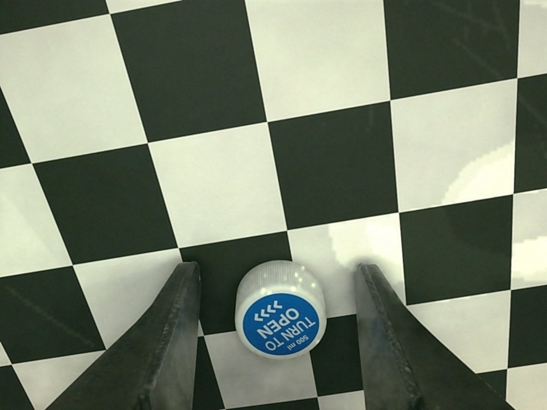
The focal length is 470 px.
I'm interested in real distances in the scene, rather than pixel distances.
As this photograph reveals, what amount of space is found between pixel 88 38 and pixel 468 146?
116mm

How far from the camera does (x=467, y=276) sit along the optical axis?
0.540 feet

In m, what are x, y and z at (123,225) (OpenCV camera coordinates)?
(-0.049, 0.007, 0.155)

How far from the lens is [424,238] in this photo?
0.520ft

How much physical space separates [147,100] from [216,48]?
26 mm

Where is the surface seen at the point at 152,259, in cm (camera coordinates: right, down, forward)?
(-4.1, 1.8, 16.1)

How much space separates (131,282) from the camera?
0.164 meters

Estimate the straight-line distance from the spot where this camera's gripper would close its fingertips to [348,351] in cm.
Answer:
3.7

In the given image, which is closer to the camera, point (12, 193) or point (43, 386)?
point (12, 193)

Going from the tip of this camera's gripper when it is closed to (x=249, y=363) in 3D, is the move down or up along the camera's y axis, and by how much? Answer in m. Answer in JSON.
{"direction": "down", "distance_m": 0.027}

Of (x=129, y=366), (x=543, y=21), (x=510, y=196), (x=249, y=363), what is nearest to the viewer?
(x=129, y=366)

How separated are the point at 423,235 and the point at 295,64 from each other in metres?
0.071

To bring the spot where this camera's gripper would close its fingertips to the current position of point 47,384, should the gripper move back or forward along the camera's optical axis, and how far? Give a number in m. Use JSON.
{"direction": "forward", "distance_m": 0.019}

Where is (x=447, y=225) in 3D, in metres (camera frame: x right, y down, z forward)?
(0.057, 0.007, 0.157)

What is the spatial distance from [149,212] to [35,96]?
0.047m

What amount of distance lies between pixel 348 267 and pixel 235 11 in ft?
0.292

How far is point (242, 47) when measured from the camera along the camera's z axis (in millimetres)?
133

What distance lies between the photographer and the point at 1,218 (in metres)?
0.154

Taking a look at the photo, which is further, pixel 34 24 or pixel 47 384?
pixel 47 384

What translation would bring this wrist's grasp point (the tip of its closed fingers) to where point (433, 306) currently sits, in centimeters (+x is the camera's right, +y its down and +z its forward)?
(5.5, 0.4, 0.6)

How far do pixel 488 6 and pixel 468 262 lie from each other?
8.1 cm

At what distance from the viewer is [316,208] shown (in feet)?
0.504

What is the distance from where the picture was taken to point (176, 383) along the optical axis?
12.7 cm

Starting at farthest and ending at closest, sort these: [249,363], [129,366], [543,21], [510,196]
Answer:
[249,363], [510,196], [543,21], [129,366]

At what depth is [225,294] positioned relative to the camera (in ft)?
0.546

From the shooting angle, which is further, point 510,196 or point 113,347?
point 510,196

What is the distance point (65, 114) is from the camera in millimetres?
140
